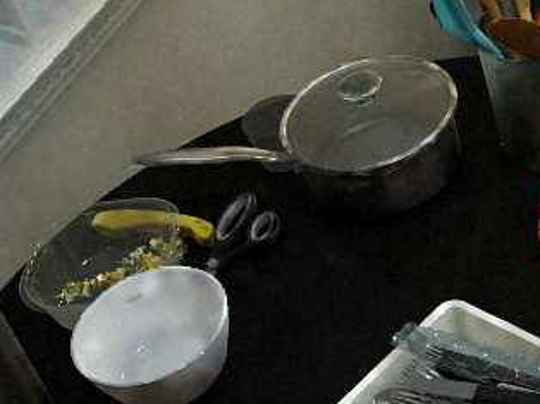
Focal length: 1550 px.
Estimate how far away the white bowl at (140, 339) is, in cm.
162.0
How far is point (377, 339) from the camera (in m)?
1.579
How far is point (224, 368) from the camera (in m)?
1.594
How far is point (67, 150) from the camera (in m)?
1.920
